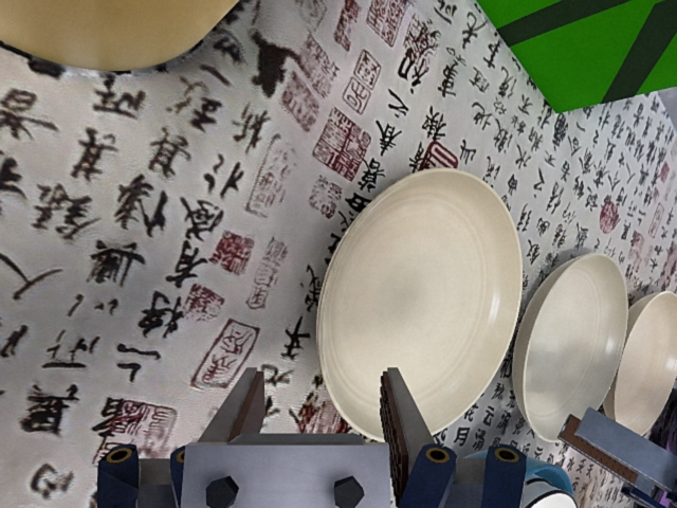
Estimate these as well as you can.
[INFO] depth to the beige plate @ <424, 247> (centimeters): 31
[INFO] farther of pixel <384, 364> and pixel <426, 463>: pixel <384, 364>
[INFO] pixel <665, 61> distance to camera (centimeters): 29
[INFO] pixel <437, 249> depth value (centimeters): 31
[INFO] pixel <426, 463> / the beige plate @ <424, 247> distance (centimeters): 21
[INFO] pixel <434, 271> depth value (centimeters): 31
[INFO] pixel <626, 22> depth estimate (centimeters): 28
[INFO] distance from camera to pixel <541, 496> (centimeters): 30
